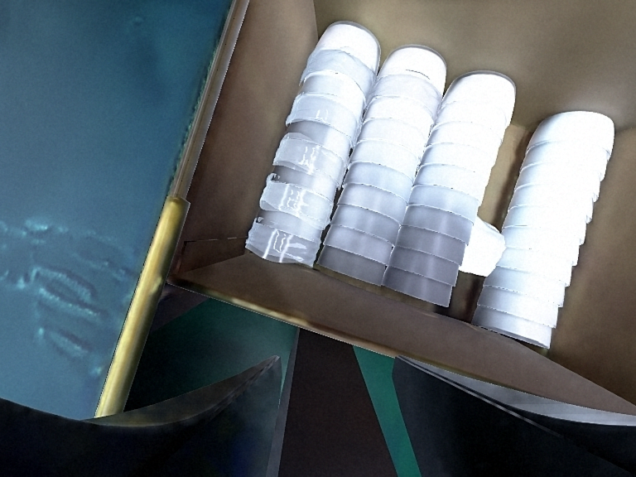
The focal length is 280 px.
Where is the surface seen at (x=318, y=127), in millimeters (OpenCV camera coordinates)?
(1, -172, 438)

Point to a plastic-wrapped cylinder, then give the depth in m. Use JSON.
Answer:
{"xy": [398, 80], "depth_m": 0.437}

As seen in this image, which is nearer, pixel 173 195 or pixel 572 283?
pixel 173 195

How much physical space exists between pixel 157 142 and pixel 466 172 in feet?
1.418

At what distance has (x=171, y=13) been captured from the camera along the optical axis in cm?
14.4

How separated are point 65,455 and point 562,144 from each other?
63.5cm

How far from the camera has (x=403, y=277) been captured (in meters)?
0.455

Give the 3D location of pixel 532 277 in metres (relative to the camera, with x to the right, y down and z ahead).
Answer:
(0.345, 0.062, 0.458)

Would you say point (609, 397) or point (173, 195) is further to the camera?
point (609, 397)

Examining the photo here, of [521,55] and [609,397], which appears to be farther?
[521,55]

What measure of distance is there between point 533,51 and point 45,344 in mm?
588

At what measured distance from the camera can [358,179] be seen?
0.448 metres

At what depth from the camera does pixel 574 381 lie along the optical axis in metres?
0.374

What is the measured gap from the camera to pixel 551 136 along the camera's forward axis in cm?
47.8

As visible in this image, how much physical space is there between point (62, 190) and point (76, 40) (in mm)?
76

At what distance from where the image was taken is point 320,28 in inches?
18.97

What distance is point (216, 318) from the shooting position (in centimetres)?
88.5

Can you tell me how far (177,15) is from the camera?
0.473ft
